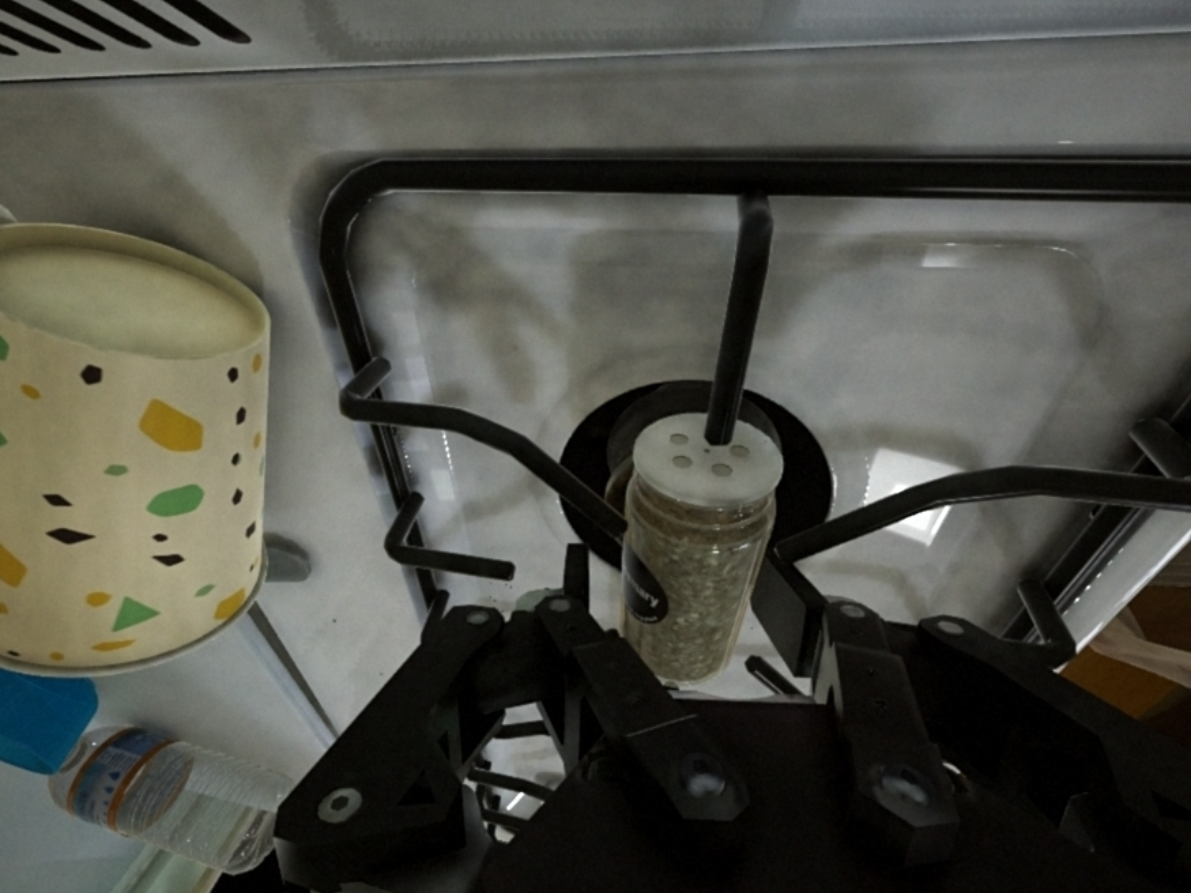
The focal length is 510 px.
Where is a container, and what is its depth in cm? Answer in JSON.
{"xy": [696, 566], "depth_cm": 13.5}
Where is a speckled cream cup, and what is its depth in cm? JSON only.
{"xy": [161, 492], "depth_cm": 13.5}
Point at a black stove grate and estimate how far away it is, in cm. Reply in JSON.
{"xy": [760, 183], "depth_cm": 11.1}
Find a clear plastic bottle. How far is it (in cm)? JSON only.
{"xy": [136, 788], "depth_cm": 37.0}
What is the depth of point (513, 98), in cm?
11.2
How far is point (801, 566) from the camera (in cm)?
20.3
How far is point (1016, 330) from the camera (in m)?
0.139
